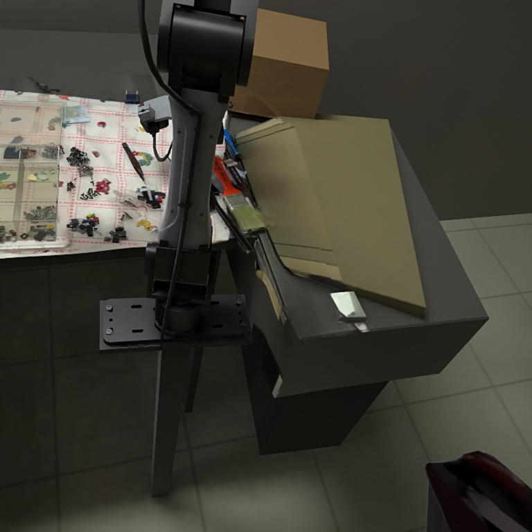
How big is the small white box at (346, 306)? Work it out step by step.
Actual span: about 4.9 cm
Edge pixels: (340, 292), (352, 320)
Apparent span = sqrt((352 - 340)^2 + (320 - 292)^2) = 30 px
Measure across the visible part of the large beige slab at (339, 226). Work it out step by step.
Actual span: about 53.6 cm
Edge pixels: (306, 118), (386, 380)
Apparent span = sqrt((386 - 306)^2 + (380 - 118)^2) = 274 px
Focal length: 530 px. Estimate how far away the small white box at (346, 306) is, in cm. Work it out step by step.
Depth = focal length * actual span / apparent span = 530 * 4.9 / 30 = 86.6 cm
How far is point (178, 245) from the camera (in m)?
0.633
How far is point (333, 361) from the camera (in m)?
0.874
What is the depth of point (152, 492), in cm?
129.3
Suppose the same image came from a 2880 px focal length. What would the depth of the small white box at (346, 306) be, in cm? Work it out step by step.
Depth = focal length * actual span / apparent span = 2880 * 4.9 / 30 = 470.4 cm
